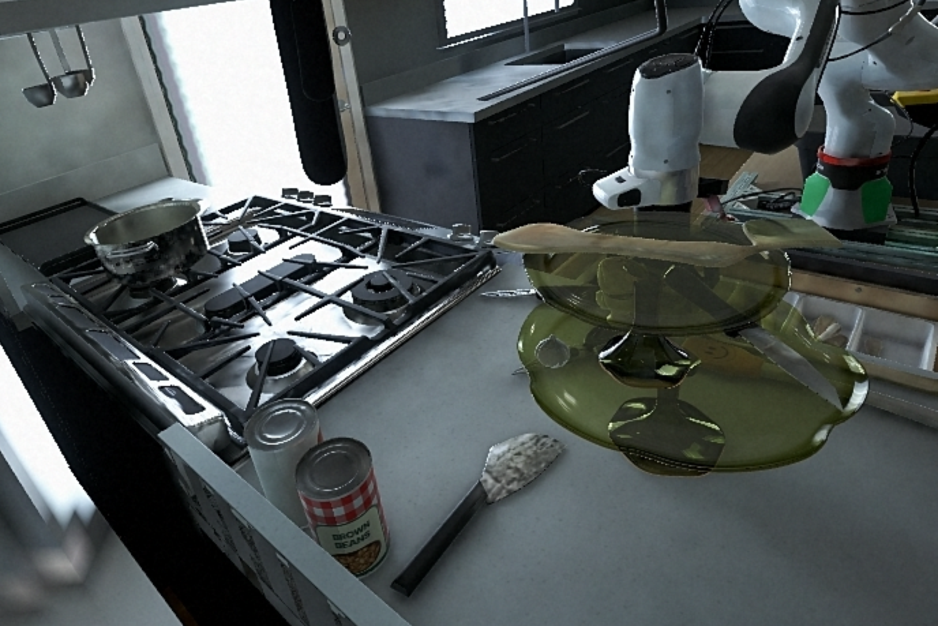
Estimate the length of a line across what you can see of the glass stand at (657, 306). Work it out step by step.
True size ≈ 12.4 cm
Opposite edges: (657, 259), (658, 388)
Size in pixels = √((658 - 657)² + (388 - 259)²) = 129 px
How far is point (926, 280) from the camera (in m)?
0.903
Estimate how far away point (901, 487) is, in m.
0.533
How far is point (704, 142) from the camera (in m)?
0.754
